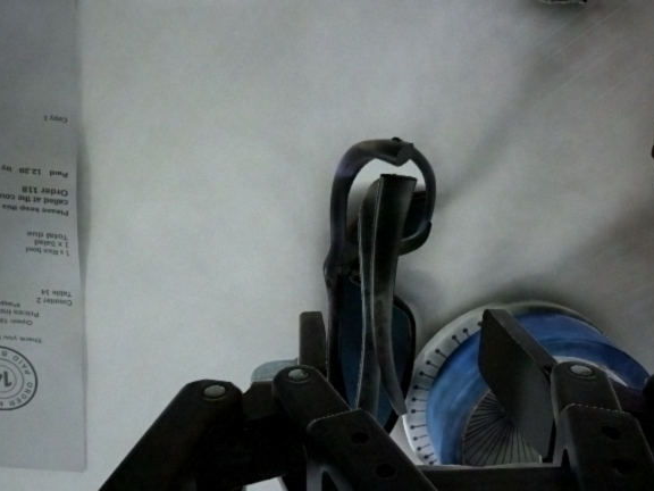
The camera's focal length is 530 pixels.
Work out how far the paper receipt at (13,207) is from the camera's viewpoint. 21 cm
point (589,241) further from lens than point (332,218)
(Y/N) Y
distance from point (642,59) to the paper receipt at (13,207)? 26 cm
